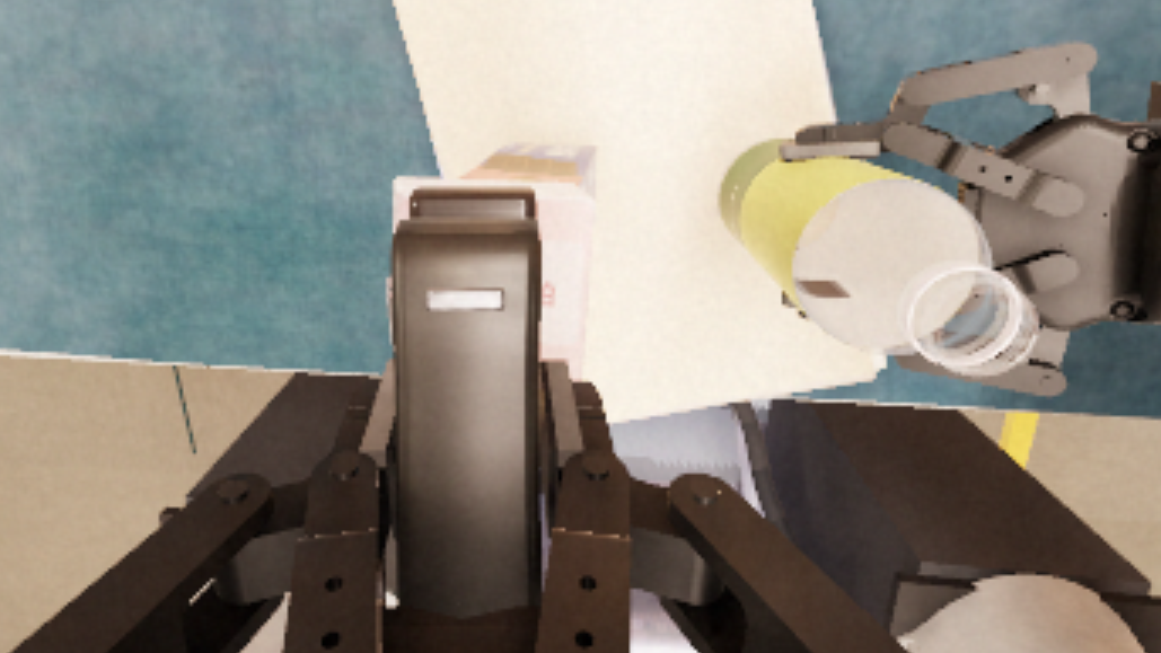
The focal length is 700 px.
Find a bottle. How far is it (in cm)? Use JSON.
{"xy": [854, 275], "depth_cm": 22.0}
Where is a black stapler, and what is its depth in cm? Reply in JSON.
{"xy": [448, 414], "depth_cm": 12.4}
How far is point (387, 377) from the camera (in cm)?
15.9
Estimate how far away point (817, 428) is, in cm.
64.5
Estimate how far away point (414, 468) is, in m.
0.125
